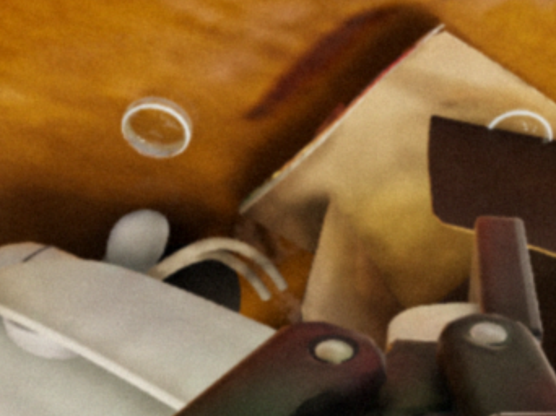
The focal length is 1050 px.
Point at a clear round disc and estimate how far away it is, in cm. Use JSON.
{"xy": [516, 121], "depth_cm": 26.0}
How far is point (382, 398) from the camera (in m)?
0.121
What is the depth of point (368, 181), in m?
0.280
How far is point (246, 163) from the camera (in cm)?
28.1
